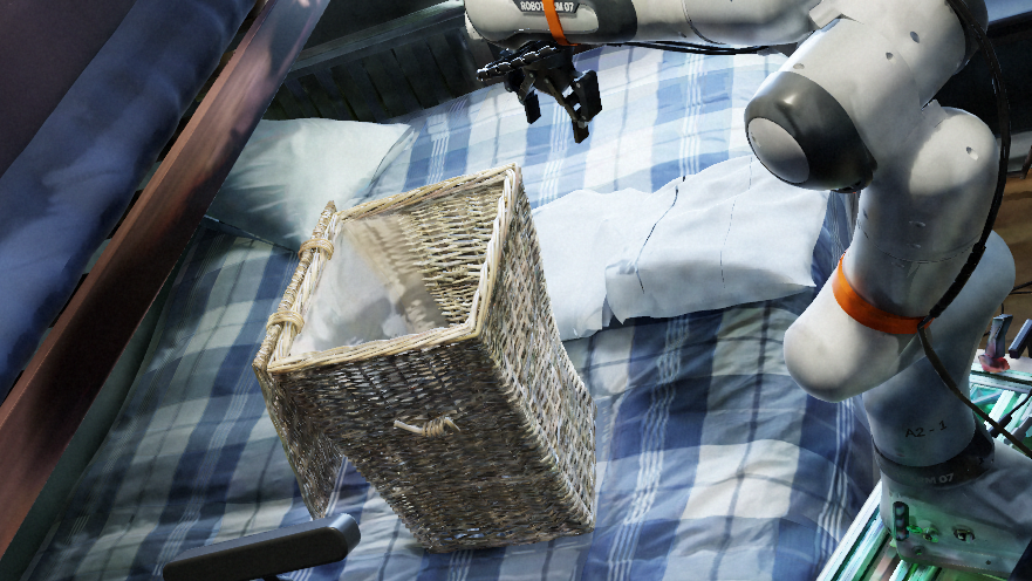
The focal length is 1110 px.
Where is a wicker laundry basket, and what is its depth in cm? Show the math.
Location: (368, 309)
Edges: (385, 197), (458, 550)
Size in pixels = sqrt((458 - 385)^2 + (550 - 197)^2) = 360 px
Actual size ≈ 57.2 cm
Depth = focal length * actual size / size in pixels = 1110 * 57.2 / 360 = 176.4 cm
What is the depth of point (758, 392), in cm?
178.7
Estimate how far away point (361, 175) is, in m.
2.753
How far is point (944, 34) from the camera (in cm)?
89.5
